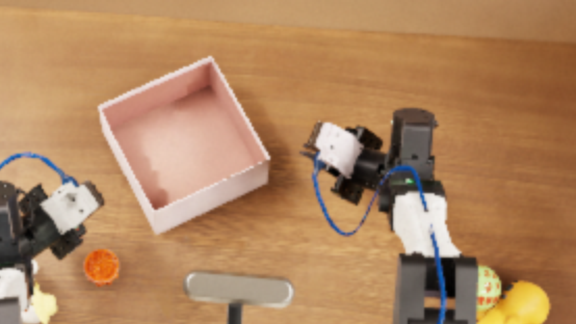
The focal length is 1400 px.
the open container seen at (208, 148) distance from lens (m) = 2.16
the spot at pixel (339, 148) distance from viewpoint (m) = 1.94
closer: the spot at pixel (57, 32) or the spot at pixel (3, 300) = spot at pixel (3, 300)
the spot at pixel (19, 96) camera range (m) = 2.18
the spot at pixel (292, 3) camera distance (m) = 2.18
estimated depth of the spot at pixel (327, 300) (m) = 2.07
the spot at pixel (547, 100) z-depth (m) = 2.22
